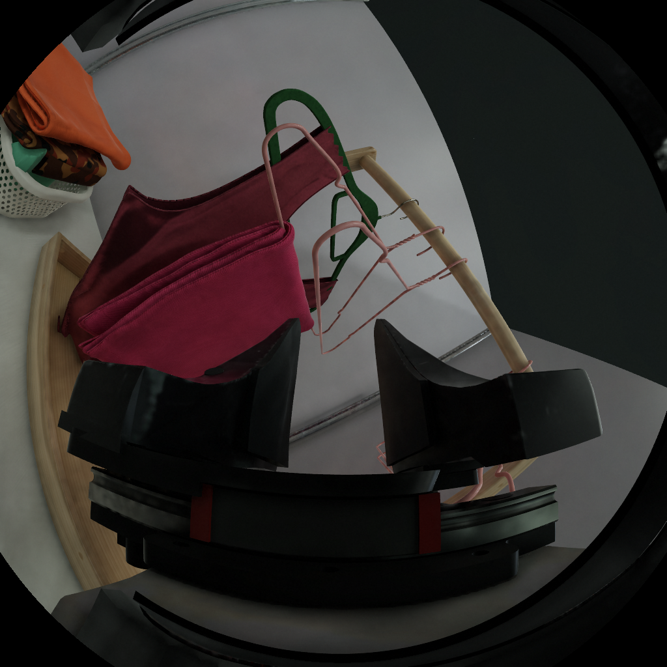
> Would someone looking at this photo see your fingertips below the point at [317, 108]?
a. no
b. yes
b
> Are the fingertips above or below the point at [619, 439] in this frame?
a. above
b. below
a
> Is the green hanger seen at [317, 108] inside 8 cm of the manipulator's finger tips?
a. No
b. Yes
a
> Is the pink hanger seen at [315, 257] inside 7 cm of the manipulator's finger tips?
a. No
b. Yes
b
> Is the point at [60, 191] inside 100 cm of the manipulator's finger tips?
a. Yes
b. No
a
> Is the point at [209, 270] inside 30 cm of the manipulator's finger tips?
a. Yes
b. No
a
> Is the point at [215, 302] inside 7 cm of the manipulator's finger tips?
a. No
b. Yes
a
